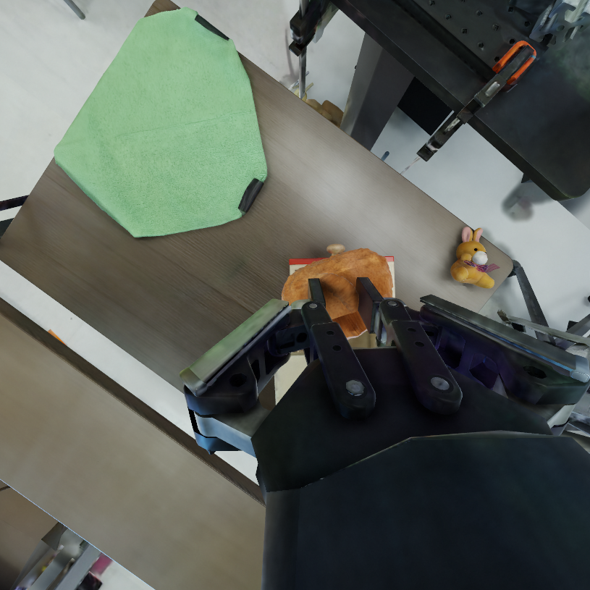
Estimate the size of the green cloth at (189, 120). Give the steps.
Real size ≈ 28.9 cm
Endpoints: (121, 225), (236, 49)
Apparent size = √((236 − 121)² + (225 − 49)²) = 210 px
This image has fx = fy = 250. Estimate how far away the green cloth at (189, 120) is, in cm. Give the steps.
Distance from the camera = focal length × real size / apparent size = 250 × 28.9 / 210 = 34.4 cm
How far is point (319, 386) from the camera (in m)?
0.082
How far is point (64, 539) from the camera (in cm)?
118.5
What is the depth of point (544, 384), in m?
0.078
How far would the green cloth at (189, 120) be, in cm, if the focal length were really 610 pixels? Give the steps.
Distance from the camera = focal length × real size / apparent size = 610 × 28.9 / 210 = 83.9 cm
